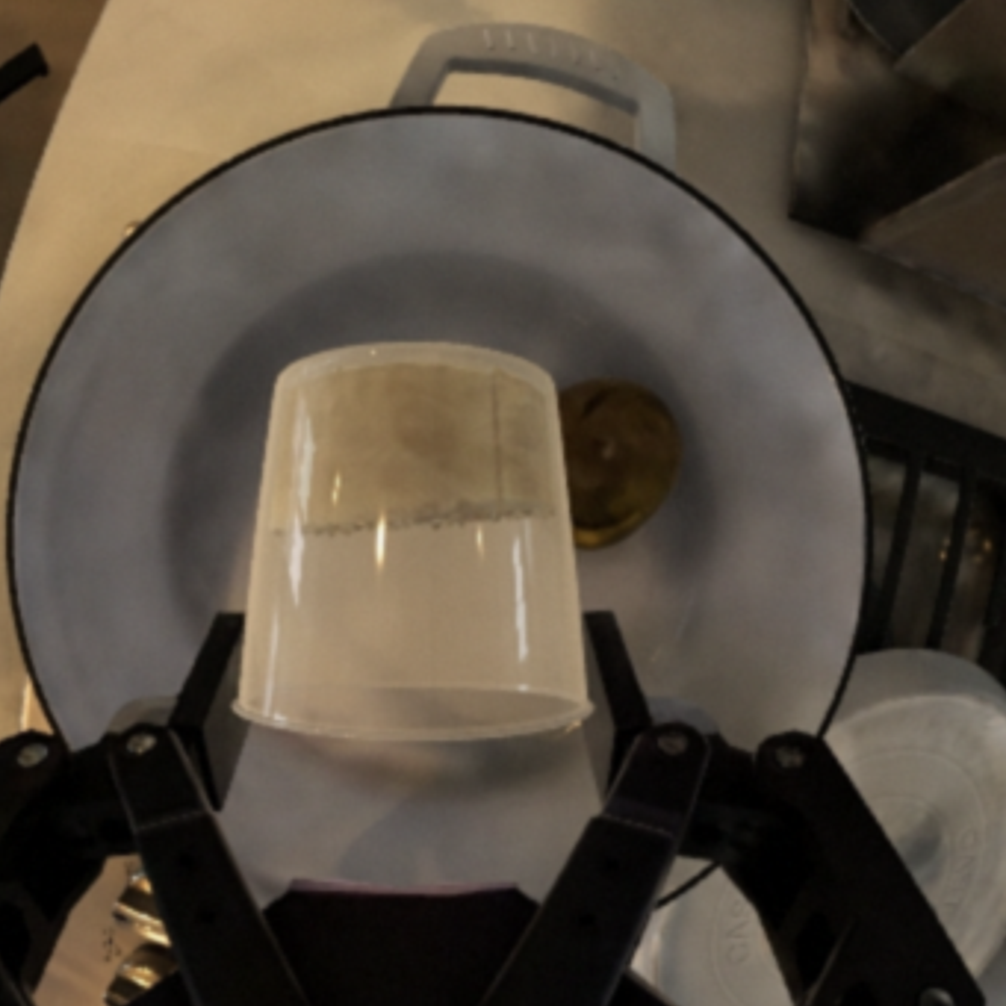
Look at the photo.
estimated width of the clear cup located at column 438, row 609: 2.2 inches
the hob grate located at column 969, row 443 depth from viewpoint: 11.5 inches
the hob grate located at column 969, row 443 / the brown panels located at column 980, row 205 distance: 4.4 inches
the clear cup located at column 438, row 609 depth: 4.4 inches
